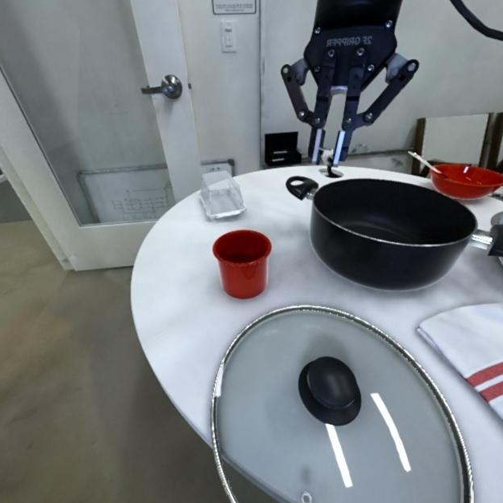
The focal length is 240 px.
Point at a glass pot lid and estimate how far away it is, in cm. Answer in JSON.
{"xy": [373, 426], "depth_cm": 21.8}
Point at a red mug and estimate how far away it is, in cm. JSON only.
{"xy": [237, 255], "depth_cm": 42.6}
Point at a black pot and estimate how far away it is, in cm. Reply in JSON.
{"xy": [375, 226], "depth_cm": 53.5}
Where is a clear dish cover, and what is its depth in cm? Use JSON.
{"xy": [223, 194], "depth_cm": 56.7}
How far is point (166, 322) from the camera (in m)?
0.35
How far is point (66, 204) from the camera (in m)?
1.32
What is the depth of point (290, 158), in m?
1.51
